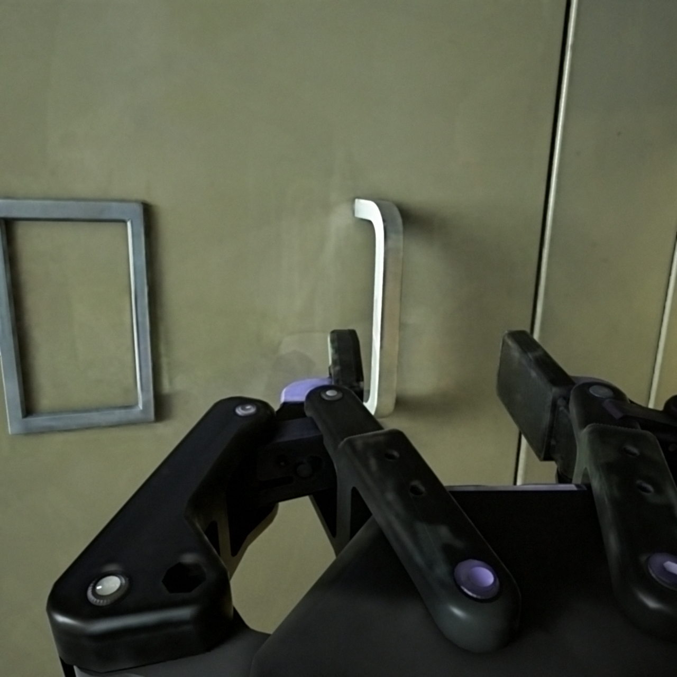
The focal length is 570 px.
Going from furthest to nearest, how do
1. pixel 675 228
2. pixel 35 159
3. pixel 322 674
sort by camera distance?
pixel 675 228
pixel 35 159
pixel 322 674

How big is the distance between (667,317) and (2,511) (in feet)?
1.109

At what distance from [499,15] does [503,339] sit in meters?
0.160

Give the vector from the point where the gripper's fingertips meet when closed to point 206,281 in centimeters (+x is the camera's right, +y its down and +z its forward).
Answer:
(-8.0, -2.9, 5.7)

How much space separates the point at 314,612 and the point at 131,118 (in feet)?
0.627

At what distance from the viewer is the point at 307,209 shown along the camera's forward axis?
0.777 feet

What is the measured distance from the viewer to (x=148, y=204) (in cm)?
21.6

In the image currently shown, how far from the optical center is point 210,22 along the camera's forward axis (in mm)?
209

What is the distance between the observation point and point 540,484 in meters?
0.101

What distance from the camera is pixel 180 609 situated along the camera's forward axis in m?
0.073

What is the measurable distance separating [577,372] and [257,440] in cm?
24.0

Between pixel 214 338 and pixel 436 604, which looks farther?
pixel 214 338

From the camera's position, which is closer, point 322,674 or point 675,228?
point 322,674

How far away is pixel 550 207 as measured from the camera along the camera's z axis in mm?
274

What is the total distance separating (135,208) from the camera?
8.40 inches

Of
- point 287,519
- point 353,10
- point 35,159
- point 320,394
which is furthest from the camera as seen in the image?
point 287,519

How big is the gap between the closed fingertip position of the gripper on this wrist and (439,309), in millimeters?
100

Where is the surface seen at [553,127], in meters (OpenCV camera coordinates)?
(0.102, -0.100, 0.269)

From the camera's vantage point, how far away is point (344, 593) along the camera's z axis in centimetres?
7.8

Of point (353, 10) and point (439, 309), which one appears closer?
point (353, 10)

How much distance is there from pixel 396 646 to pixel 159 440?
0.188 metres

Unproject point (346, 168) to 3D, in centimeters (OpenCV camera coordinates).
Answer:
(0.3, -7.1, 23.8)

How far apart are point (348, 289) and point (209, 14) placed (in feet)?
0.388

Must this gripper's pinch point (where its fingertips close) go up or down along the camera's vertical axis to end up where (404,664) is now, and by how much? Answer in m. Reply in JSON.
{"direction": "down", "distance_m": 0.034}

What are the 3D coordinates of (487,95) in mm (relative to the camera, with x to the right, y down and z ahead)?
(66, -107, 251)

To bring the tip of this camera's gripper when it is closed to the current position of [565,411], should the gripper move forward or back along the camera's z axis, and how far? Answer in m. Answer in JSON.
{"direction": "back", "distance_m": 0.042}

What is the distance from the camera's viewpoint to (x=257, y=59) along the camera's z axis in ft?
0.712
